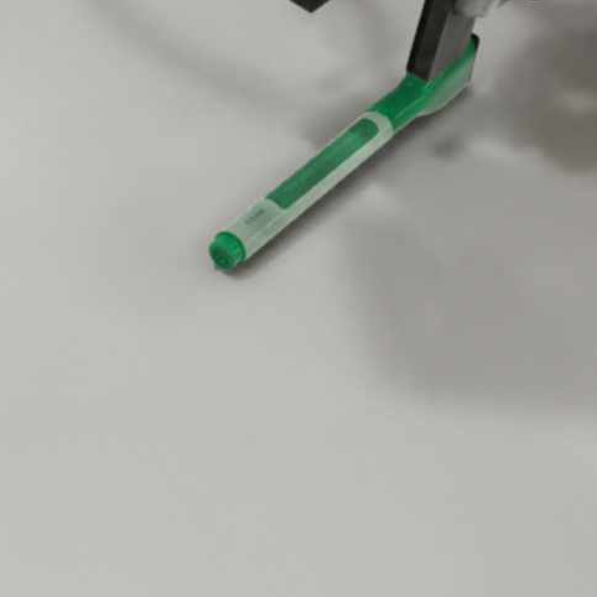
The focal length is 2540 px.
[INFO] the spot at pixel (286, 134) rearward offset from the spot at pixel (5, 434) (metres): 0.106
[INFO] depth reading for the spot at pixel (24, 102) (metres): 0.725
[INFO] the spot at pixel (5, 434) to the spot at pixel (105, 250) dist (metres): 0.075
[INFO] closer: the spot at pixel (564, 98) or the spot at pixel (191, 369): spot at pixel (191, 369)
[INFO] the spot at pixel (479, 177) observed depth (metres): 0.737
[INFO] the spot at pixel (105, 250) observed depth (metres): 0.685
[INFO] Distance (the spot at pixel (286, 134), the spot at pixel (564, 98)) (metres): 0.093
